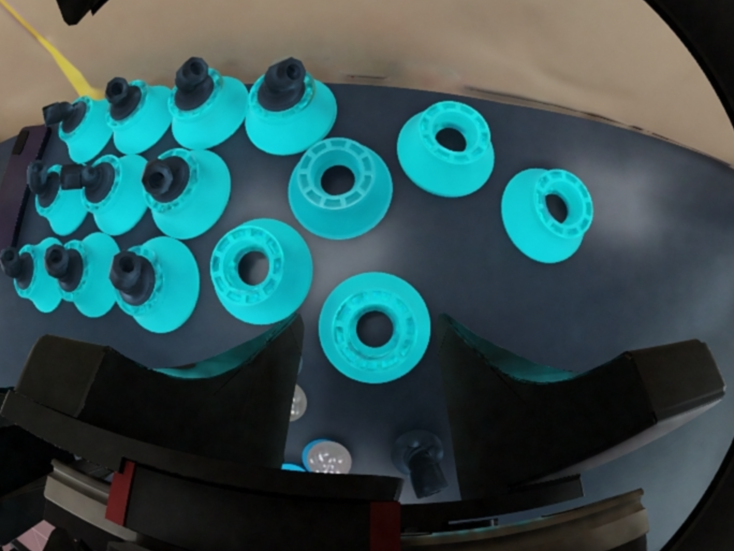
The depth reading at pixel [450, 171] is 182 millimetres.
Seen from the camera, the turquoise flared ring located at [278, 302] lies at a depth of 181 millimetres.
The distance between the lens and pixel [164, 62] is 196 millimetres.
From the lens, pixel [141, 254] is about 171 millimetres away.
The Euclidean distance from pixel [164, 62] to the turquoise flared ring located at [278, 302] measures 209 millimetres.
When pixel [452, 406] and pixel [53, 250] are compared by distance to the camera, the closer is pixel [452, 406].
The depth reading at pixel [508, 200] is 193 millimetres.
